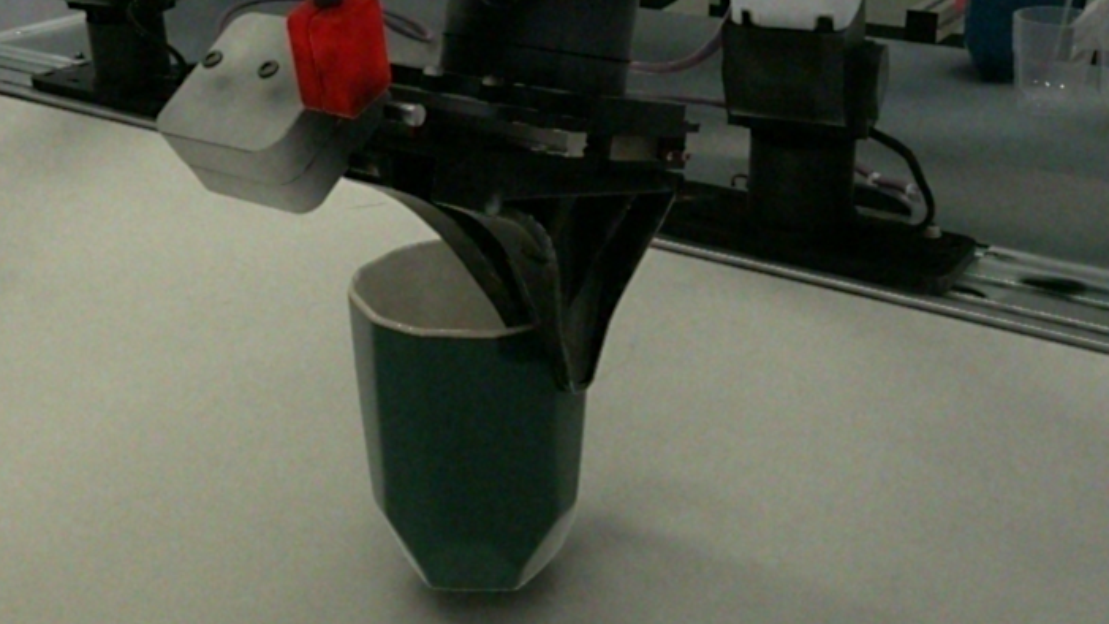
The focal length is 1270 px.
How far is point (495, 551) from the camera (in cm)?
44.3
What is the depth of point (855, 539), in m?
0.505
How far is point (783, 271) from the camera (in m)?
0.737
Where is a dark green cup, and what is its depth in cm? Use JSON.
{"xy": [476, 490], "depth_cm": 43.0}
